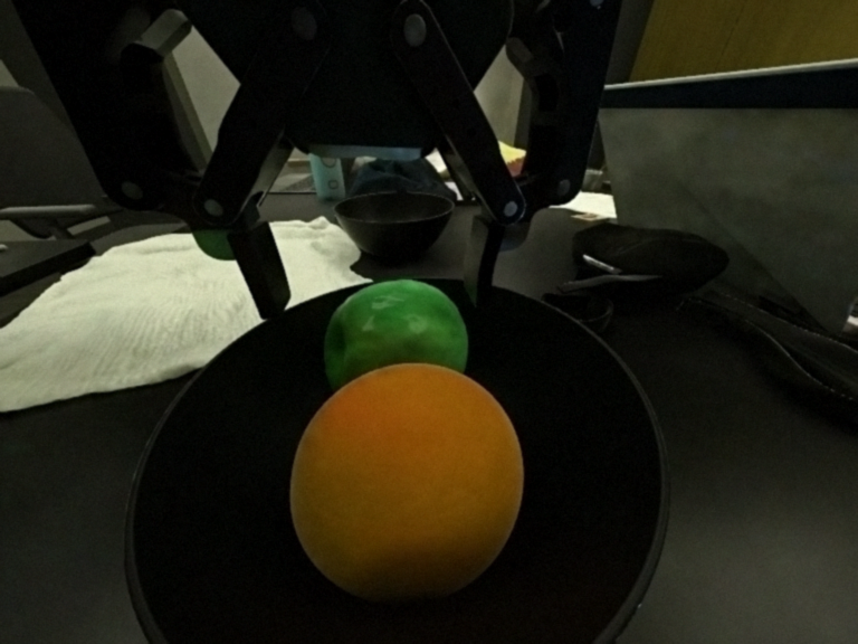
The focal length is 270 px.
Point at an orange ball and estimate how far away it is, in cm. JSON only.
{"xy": [384, 454], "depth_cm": 6.5}
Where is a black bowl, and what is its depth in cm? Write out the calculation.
Location: (373, 231)
Endpoints: (341, 225), (446, 225)
Span in the image = 446 - 341 = 105 px
Actual span ~ 13.9 cm
Depth = focal length * actual span / span in the image = 270 * 13.9 / 105 = 35.7 cm
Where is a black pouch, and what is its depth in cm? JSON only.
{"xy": [665, 255], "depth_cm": 28.7}
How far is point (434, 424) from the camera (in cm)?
6.9
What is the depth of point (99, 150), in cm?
7.3
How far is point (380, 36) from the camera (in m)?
0.070
